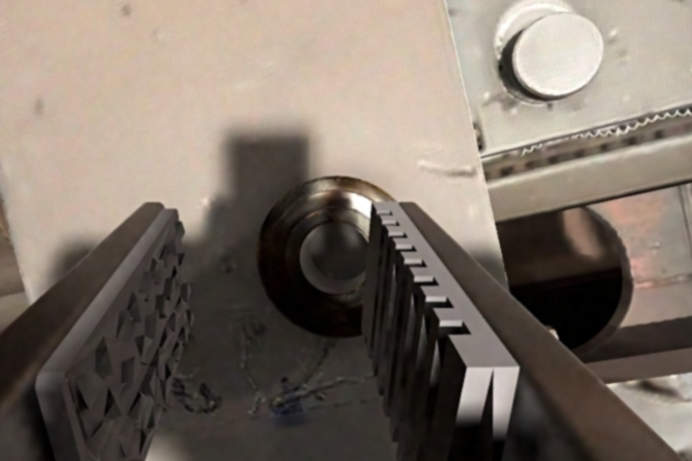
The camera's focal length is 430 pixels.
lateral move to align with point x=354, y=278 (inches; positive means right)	+1
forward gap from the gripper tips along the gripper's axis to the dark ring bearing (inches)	2
